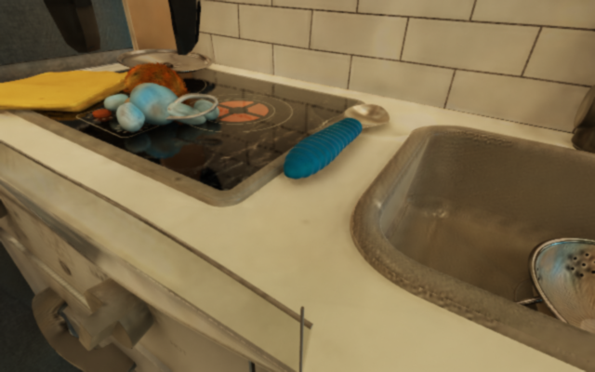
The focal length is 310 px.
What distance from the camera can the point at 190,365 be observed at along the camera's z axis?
173 millimetres

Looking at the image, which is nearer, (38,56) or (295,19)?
(295,19)

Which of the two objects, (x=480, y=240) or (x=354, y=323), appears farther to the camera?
(x=480, y=240)

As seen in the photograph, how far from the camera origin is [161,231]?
0.340 ft

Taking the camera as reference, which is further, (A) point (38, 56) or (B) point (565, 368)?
(A) point (38, 56)

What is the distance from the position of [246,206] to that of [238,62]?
30.0 cm

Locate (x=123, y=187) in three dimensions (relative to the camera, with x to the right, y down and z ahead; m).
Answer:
(-0.094, 0.001, 0.167)

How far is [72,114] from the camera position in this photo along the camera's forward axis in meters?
0.240

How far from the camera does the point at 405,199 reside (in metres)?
0.267

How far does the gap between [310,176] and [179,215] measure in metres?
0.075

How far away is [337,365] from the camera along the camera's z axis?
0.093 metres

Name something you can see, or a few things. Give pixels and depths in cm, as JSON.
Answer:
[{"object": "plush toy", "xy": [146, 102], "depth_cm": 21.1}, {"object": "stove knob", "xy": [123, 304], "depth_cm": 15.6}, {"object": "yellow folded cloth", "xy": [70, 86], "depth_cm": 27.8}, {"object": "spoon", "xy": [304, 166], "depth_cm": 17.1}]

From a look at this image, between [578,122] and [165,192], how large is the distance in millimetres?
276

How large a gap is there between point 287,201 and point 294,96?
6.50 inches

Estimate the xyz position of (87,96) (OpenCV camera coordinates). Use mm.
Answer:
(-175, -75, 259)

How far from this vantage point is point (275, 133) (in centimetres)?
22.2

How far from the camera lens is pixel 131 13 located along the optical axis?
1.176ft

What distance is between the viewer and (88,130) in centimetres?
21.6
